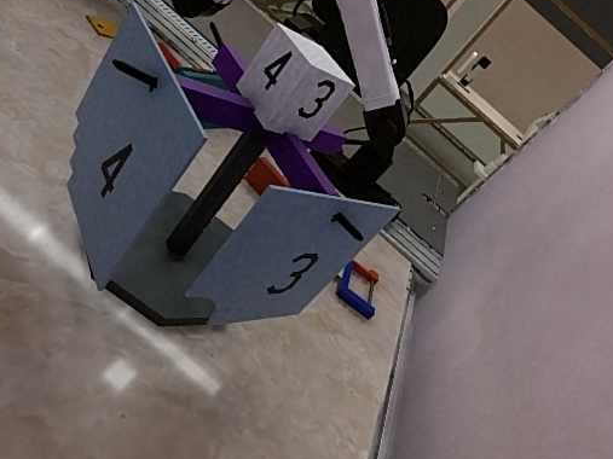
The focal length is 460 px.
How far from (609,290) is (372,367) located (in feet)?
0.822

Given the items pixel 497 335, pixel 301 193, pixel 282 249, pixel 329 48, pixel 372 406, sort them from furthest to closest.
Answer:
1. pixel 329 48
2. pixel 497 335
3. pixel 372 406
4. pixel 282 249
5. pixel 301 193

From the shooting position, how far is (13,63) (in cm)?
50.2

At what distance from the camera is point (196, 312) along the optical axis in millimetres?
406

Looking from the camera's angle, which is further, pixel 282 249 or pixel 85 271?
pixel 85 271

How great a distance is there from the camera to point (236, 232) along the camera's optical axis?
0.909 feet

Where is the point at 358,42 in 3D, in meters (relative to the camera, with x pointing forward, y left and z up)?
(0.699, -0.080, 0.287)

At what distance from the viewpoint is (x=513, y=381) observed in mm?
434

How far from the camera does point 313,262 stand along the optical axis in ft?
1.185

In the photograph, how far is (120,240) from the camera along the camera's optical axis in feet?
0.999

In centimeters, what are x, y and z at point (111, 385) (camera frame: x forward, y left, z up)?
(33.0, 13.5, -10.9)

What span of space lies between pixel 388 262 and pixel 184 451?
47.5 centimetres

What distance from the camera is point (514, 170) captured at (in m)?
0.886

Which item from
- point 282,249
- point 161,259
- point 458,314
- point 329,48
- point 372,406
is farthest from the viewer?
point 329,48

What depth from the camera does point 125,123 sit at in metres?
0.312

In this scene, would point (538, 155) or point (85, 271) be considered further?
point (538, 155)

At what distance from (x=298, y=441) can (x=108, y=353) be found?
0.171 m

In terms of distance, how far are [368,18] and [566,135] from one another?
40.3cm

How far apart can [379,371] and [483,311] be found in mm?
162

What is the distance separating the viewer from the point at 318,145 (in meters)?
0.417

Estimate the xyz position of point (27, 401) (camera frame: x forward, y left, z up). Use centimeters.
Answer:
(29.2, 17.1, -10.5)

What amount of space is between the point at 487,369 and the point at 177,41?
28.20 inches

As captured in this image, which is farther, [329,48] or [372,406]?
[329,48]
